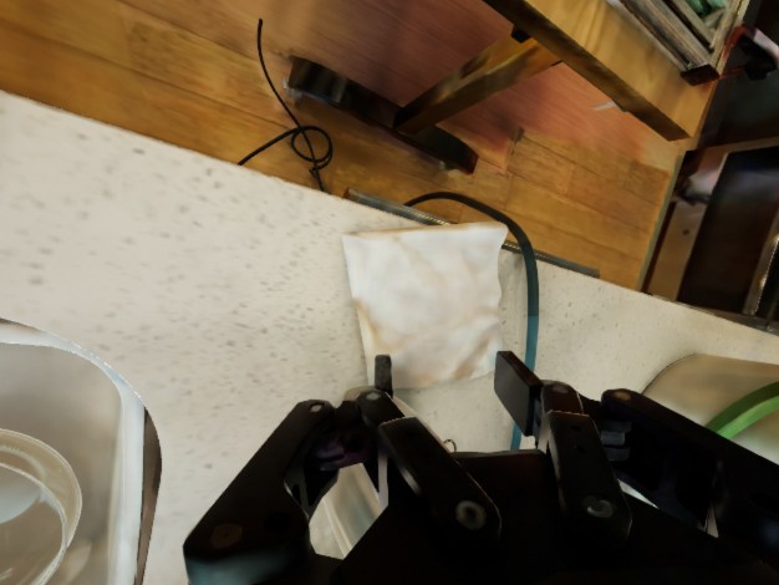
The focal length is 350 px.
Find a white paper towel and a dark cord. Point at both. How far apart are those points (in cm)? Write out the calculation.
White paper towel: pixel (448, 301), depth ≈ 26.2 cm
Dark cord: pixel (529, 269), depth ≈ 27.5 cm
Offset in the image plane ≈ 7.0 cm
Depth offset = 27.5 - 26.2 = 1.3 cm
Straight-line distance = sqrt(offset in the image plane^2 + depth offset^2) = sqrt(7.0^2 + 1.3^2) = 7.1 cm
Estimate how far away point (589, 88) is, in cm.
140.4
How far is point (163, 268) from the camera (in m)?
0.193
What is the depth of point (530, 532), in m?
0.071
